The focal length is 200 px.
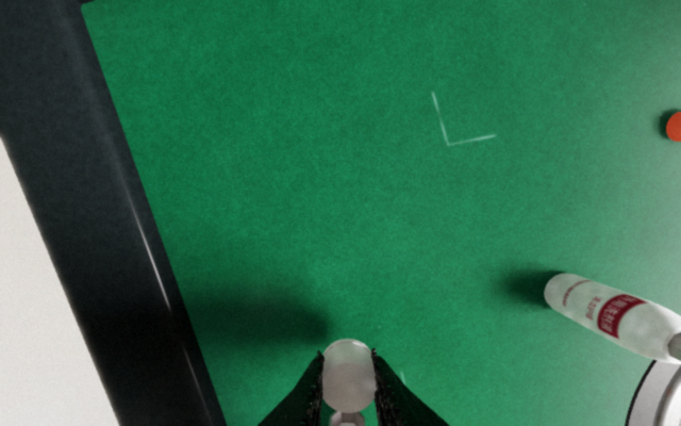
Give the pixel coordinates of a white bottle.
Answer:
(635, 325)

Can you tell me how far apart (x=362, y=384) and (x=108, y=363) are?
0.17 metres

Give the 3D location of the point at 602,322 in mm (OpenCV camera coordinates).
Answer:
(138, 57, 107)

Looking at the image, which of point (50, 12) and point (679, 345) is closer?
point (679, 345)

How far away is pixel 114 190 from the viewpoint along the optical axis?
12.1cm

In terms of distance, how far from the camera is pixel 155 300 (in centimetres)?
12.8

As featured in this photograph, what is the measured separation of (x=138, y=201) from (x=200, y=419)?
5.82 inches

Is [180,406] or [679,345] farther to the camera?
[180,406]

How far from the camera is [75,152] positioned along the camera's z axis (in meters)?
0.12

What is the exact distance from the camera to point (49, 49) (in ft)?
0.37

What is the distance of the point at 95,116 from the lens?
0.12m

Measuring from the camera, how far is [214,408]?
14.2cm

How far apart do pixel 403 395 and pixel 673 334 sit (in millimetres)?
124

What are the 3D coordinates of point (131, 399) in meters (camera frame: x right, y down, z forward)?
(-0.139, 0.124, 0.136)

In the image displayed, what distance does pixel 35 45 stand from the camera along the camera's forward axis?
0.11 meters

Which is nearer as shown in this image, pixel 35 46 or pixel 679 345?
pixel 679 345

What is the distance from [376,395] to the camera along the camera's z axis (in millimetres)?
100

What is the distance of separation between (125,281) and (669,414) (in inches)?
15.06
